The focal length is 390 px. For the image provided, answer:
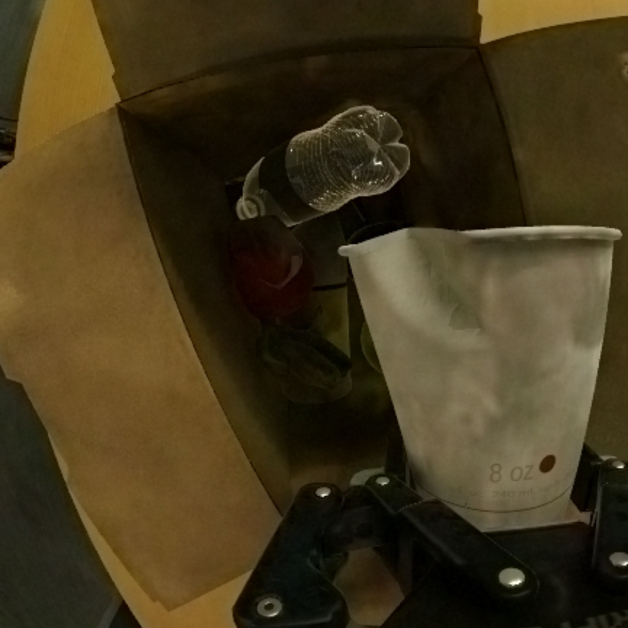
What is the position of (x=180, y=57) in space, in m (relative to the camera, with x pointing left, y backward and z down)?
(0.061, -0.136, -0.109)

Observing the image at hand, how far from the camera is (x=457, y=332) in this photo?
0.291ft

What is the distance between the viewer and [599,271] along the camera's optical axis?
0.080 m

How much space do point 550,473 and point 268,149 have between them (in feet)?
0.962

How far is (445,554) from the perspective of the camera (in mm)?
67

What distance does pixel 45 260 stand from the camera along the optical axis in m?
0.142

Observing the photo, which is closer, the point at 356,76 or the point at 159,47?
the point at 159,47

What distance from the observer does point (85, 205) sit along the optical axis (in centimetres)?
14.6

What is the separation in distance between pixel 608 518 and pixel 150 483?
17.9 cm

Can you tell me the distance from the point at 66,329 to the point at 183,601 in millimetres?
146

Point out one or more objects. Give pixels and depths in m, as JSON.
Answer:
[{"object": "water bottle", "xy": [329, 162], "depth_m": 0.231}, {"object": "red rounded toy", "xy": [275, 288], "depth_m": 0.271}, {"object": "paper cup", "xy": [509, 393], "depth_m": 0.086}]

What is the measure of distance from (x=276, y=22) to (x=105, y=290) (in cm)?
12.7

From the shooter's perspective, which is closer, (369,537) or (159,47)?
(369,537)

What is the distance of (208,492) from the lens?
167 mm

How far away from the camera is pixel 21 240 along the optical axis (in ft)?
0.450

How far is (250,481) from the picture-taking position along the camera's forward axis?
173mm

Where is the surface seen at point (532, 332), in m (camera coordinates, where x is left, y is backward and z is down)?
(-0.051, -0.081, 0.003)

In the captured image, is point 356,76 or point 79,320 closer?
point 79,320
